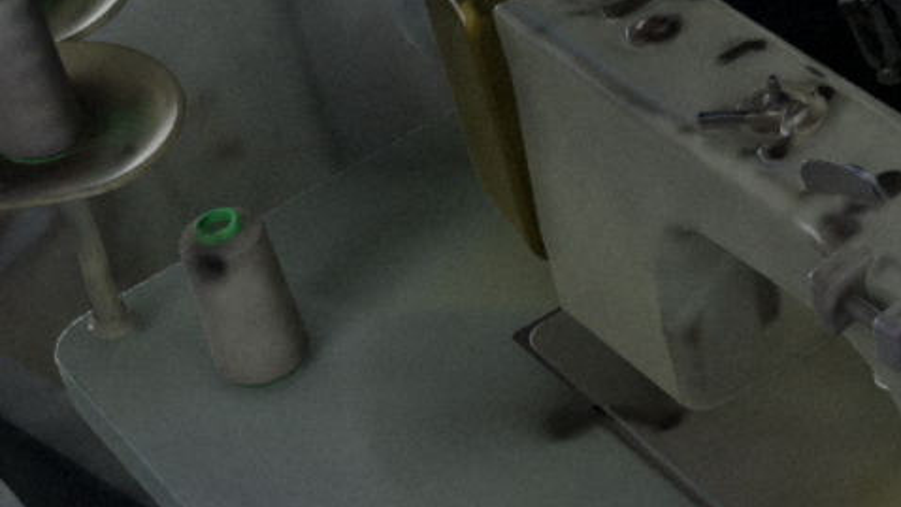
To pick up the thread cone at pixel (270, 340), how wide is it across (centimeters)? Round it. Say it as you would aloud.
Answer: six centimetres
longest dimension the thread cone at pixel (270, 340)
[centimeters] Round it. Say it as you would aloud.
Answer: eleven centimetres
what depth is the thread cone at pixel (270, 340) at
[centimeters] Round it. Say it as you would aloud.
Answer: one hundred eighty-two centimetres
